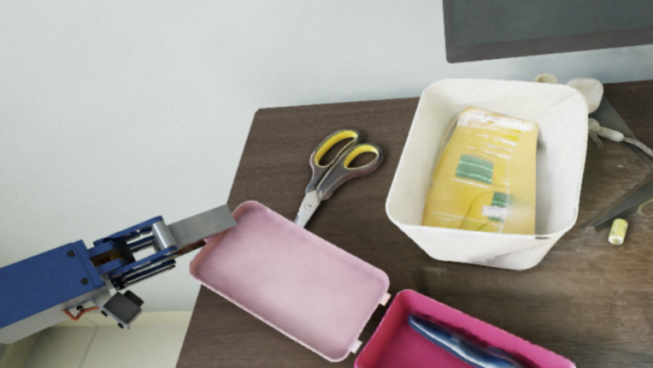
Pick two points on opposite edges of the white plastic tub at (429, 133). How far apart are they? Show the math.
Physical size ≈ 18.7 cm
Edges: (474, 263), (498, 79)
Apparent size = sqrt((498 - 474)^2 + (263 - 79)^2) = 186 px
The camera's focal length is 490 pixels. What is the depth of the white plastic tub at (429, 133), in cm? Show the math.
Distance = focal length * physical size / apparent size = 490 * 18.7 / 186 = 49.3 cm
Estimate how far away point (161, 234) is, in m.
0.39
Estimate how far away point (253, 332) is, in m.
0.47
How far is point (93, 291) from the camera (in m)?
0.37
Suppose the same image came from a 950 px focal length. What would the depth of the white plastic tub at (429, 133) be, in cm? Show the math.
Distance = focal length * physical size / apparent size = 950 * 18.7 / 186 = 95.5 cm
